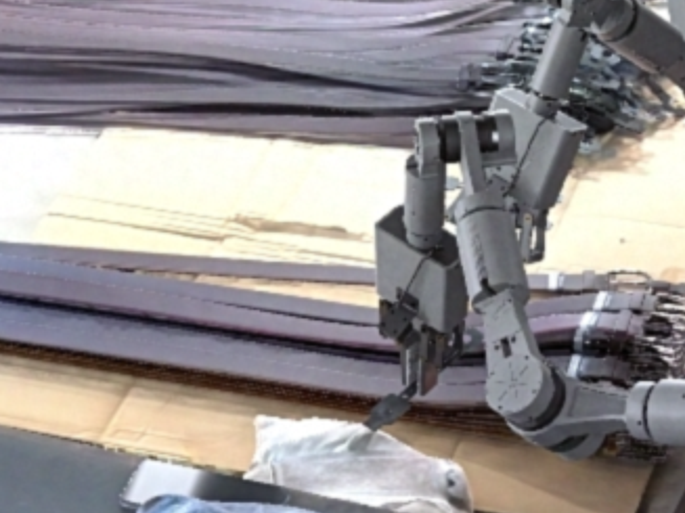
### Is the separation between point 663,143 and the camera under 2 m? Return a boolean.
false

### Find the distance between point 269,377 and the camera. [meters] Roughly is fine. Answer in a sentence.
From the lens, point 269,377 is about 4.0 m away.

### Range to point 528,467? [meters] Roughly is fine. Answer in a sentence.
In camera coordinates, point 528,467 has a depth of 3.9 m.

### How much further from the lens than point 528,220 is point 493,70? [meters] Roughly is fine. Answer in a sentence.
Point 493,70 sits deeper in the scene than point 528,220, by 0.7 m.

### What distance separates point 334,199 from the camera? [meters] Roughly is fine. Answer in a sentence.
The image puts point 334,199 at a depth of 4.4 m.

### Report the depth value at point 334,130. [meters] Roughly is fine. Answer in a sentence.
The distance from the camera to point 334,130 is 4.5 m.

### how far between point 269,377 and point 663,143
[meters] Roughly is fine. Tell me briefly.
Straight-line distance, point 269,377 to point 663,143: 0.7 m.

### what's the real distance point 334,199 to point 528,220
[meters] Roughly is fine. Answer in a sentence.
The 3D distance between point 334,199 and point 528,220 comes to 0.6 m.

